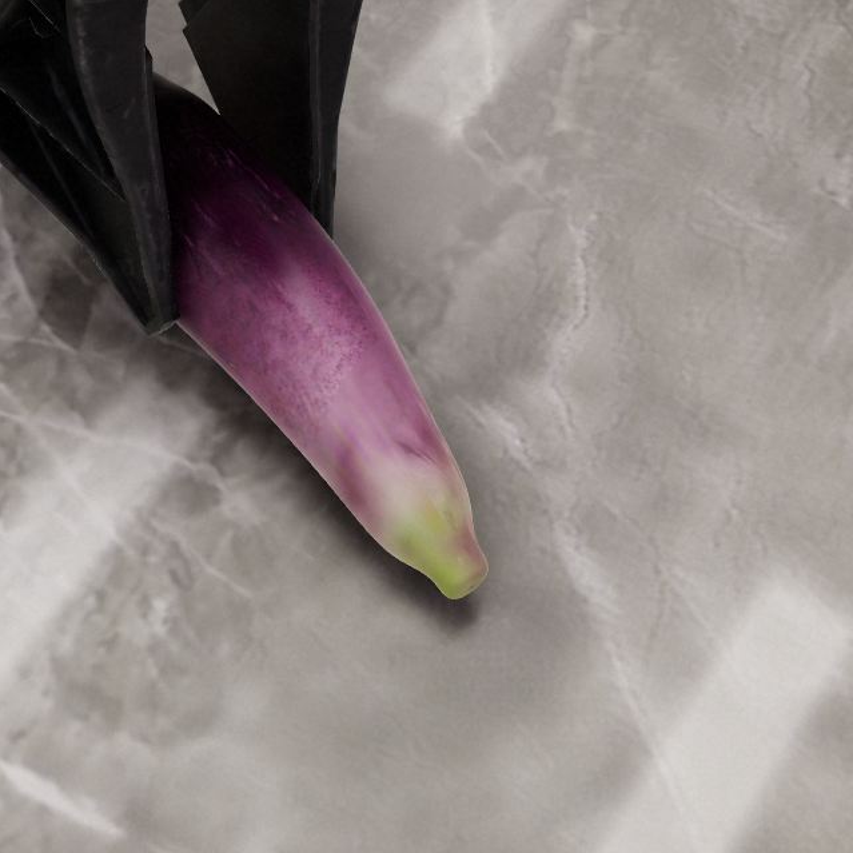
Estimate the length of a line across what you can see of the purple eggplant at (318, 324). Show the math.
Physical size ≈ 3.8 cm
Endpoints: (245, 391), (363, 285)
Apparent size = √((363 - 245)² + (391 - 285)²) = 159 px
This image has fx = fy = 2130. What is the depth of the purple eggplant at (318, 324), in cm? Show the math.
Depth = focal length · physical size / apparent size = 2130 · 3.8 / 159 = 50.9 cm
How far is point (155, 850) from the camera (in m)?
0.47
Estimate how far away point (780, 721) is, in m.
0.48
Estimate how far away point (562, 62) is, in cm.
59.6
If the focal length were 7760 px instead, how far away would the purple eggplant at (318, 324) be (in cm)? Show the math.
Depth = focal length · physical size / apparent size = 7760 · 3.8 / 159 = 185.5 cm
